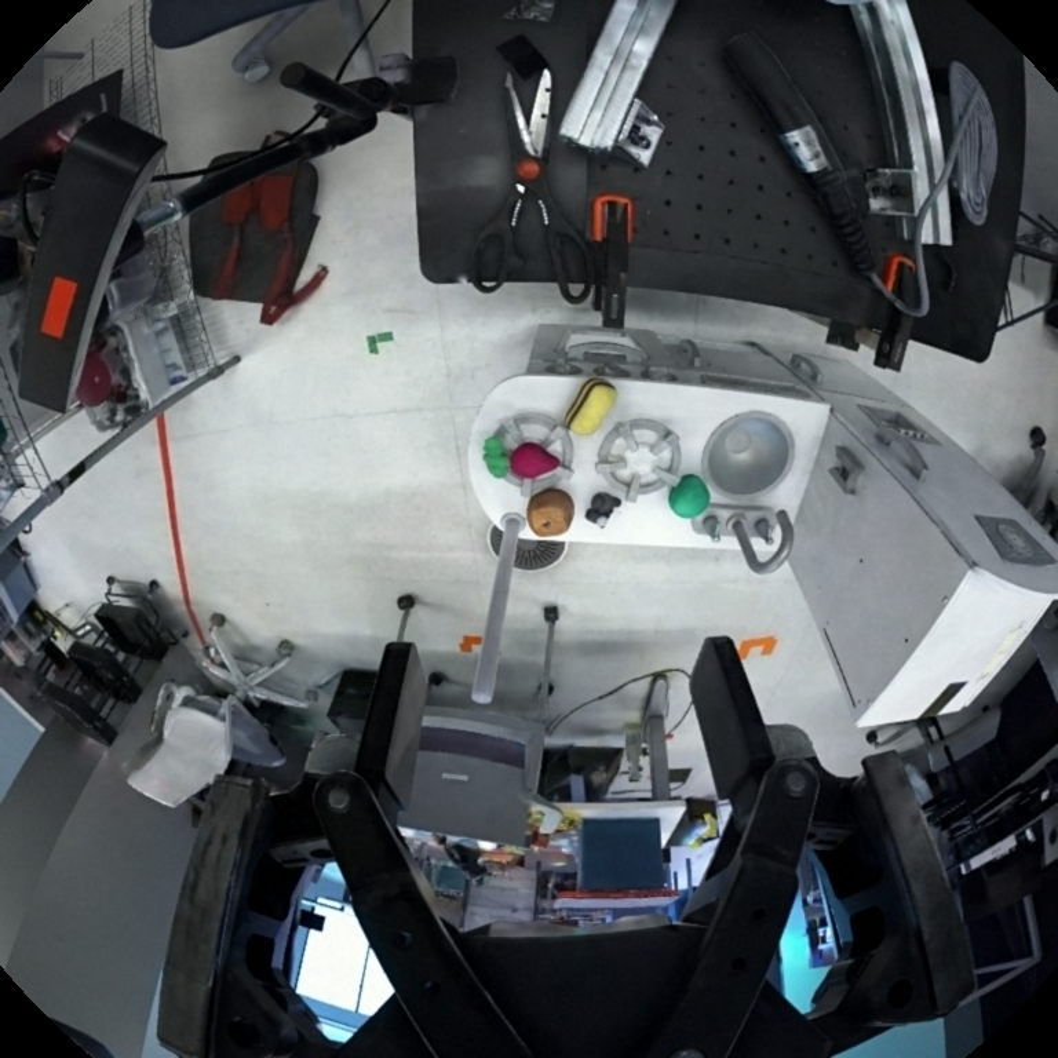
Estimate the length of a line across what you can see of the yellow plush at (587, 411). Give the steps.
Physical size ≈ 8.6 cm
Edge pixels: (575, 432), (606, 380)
Apparent size = √((606 - 575)² + (432 - 380)²) = 61 px
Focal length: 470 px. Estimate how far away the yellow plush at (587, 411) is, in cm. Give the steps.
Distance from the camera = focal length × physical size / apparent size = 470 × 8.6 / 61 = 66.3 cm
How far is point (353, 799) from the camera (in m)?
0.073
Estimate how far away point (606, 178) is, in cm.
28.7
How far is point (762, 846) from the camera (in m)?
0.064
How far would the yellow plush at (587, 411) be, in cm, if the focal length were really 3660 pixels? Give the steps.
Distance from the camera = focal length × physical size / apparent size = 3660 × 8.6 / 61 = 516.0 cm
